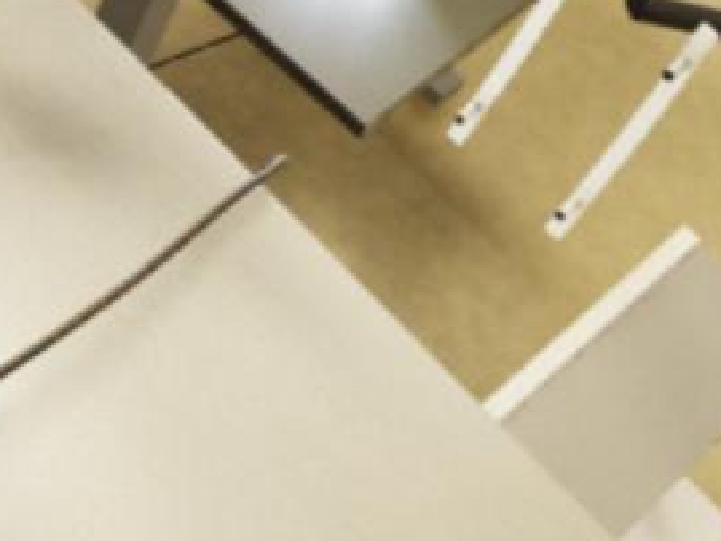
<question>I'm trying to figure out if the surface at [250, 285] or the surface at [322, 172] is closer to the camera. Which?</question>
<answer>the surface at [250, 285]</answer>
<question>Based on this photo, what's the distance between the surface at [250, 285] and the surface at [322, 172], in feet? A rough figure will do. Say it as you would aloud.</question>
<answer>five feet</answer>
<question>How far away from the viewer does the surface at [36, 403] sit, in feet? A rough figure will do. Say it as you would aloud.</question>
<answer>six feet</answer>
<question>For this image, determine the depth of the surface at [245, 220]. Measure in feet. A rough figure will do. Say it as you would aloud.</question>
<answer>six feet</answer>
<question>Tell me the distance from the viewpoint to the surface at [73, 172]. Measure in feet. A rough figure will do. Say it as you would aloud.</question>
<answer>six feet</answer>
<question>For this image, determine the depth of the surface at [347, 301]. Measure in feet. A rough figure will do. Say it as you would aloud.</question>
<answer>six feet</answer>
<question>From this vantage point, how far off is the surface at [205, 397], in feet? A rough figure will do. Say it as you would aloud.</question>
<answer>six feet</answer>
